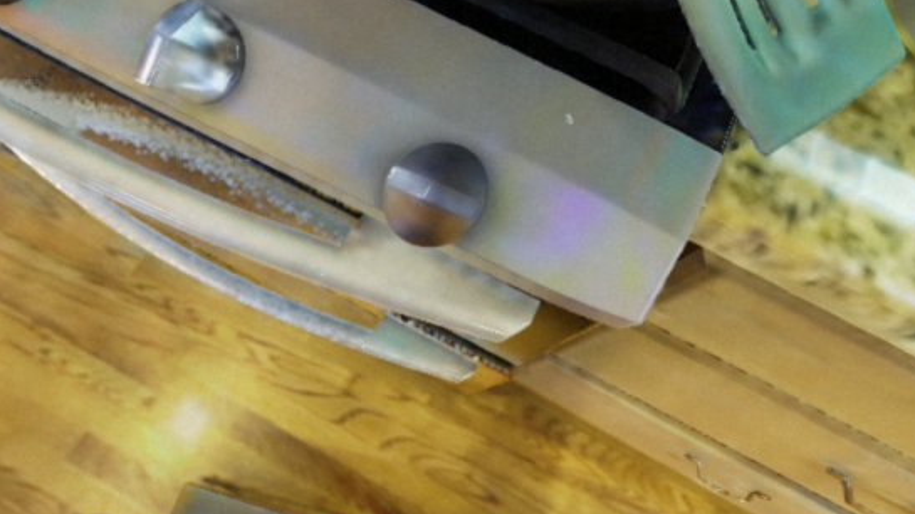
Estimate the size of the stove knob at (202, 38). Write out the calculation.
Real span ~ 4.9 cm
Edges: (177, 98), (216, 6)
Apparent span = sqrt((216 - 177)**2 + (98 - 6)**2) = 100 px
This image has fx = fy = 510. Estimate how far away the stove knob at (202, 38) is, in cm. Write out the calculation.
Distance from the camera = focal length * real span / apparent span = 510 * 4.9 / 100 = 25.0 cm
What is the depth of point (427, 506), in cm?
99.6
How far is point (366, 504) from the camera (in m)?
0.986
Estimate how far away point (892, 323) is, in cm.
24.9
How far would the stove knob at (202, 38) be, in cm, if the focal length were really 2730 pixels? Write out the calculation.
Distance from the camera = focal length * real span / apparent span = 2730 * 4.9 / 100 = 133.8 cm
